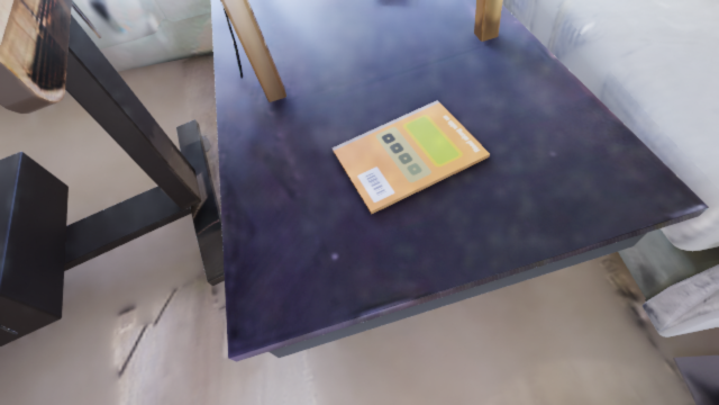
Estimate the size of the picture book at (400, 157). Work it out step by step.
True size ≈ 19.4 cm
Edge pixels: (351, 181), (463, 127)
Size in the image = sqrt((463 - 351)^2 + (181 - 127)^2) = 124 px
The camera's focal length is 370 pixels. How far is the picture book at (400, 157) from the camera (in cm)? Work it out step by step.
Depth = focal length * true size / size in the image = 370 * 19.4 / 124 = 57.9 cm
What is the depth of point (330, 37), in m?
0.772
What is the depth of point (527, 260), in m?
0.442
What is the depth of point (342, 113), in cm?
63.7
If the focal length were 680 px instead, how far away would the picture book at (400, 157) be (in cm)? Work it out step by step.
Depth = focal length * true size / size in the image = 680 * 19.4 / 124 = 106.4 cm
